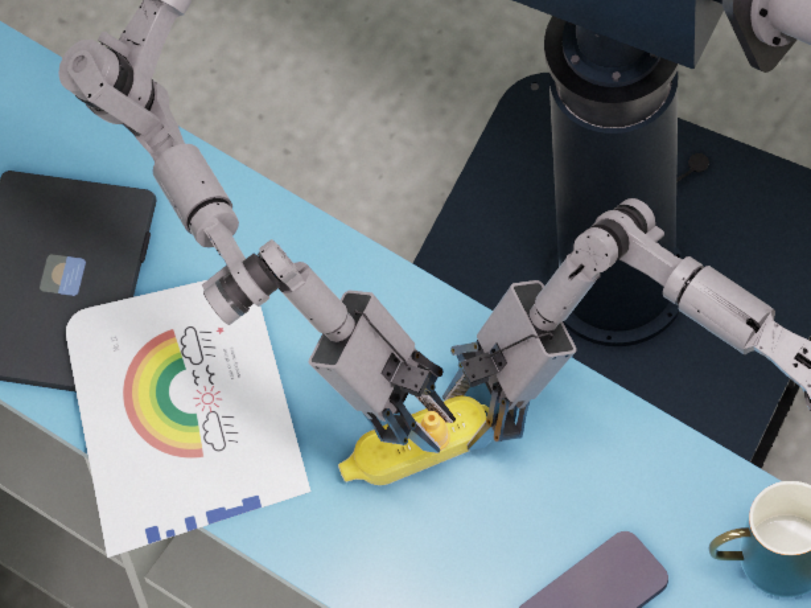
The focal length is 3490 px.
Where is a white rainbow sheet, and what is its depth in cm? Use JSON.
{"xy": [151, 455], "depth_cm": 396.5}
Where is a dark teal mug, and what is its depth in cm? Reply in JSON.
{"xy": [777, 542], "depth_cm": 385.7}
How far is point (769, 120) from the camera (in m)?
5.058
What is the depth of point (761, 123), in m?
5.057
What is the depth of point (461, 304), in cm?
402.5
